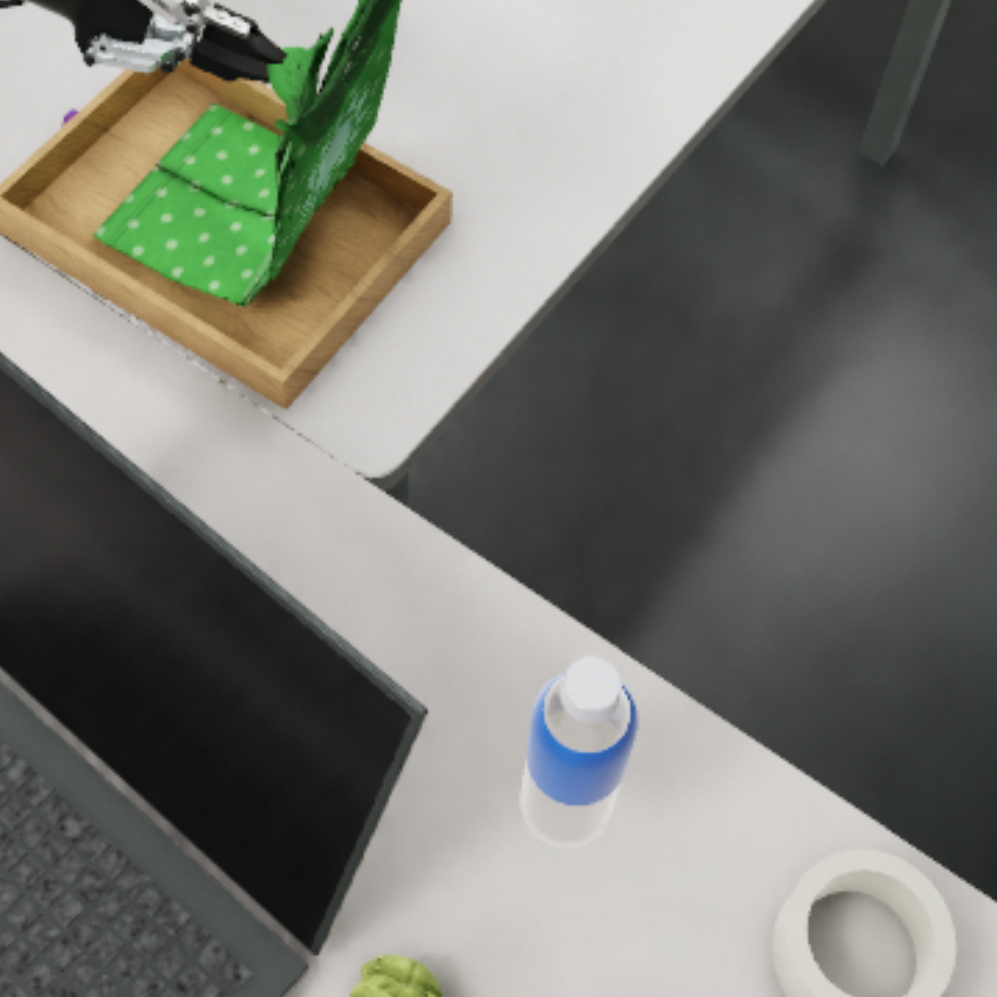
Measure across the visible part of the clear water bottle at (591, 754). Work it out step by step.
Physical size ≈ 5.8 cm
Edge pixels: (527, 739), (626, 763)
Size in the image = √((626 − 527)² + (763 − 739)²) = 102 px
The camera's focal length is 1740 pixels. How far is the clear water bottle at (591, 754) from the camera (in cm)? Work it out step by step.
Distance = focal length × physical size ÷ size in the image = 1740 × 5.8 ÷ 102 = 98.9 cm
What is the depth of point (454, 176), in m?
1.406
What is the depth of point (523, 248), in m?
1.372
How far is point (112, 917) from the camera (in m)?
1.056
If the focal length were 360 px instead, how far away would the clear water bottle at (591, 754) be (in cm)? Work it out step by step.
Distance = focal length × physical size ÷ size in the image = 360 × 5.8 ÷ 102 = 20.5 cm
